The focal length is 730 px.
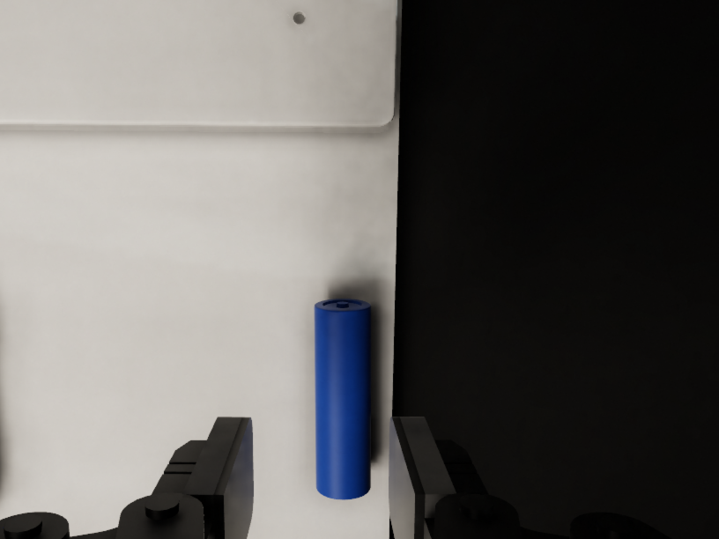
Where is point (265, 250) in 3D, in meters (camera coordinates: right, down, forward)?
(-0.024, -0.005, 0.190)

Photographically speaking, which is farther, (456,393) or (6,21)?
(456,393)

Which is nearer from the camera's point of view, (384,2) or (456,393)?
(384,2)

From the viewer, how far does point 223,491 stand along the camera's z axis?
0.115 meters

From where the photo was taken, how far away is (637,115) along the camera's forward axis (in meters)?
0.195

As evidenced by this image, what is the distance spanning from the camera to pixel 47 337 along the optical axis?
19.1 centimetres

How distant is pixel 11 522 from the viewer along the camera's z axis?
99mm

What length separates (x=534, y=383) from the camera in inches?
8.11

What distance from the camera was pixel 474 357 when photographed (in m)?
0.204

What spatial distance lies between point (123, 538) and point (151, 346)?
0.098 m

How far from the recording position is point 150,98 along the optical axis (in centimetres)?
16.9

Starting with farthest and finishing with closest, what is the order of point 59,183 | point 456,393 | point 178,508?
point 456,393
point 59,183
point 178,508

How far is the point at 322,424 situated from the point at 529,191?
82 millimetres

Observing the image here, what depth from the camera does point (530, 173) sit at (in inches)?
7.72

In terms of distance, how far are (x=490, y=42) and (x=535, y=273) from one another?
0.202 ft

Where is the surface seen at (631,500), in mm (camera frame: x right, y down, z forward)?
(77, 66, 213)

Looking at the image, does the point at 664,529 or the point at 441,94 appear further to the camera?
the point at 664,529

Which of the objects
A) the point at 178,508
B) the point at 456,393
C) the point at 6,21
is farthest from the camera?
the point at 456,393

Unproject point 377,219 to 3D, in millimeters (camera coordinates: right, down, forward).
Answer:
(5, -13, 190)

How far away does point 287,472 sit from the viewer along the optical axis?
200 millimetres

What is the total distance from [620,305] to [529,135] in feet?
0.174

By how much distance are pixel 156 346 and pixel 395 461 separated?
8.0 cm

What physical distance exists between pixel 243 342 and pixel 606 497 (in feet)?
0.369
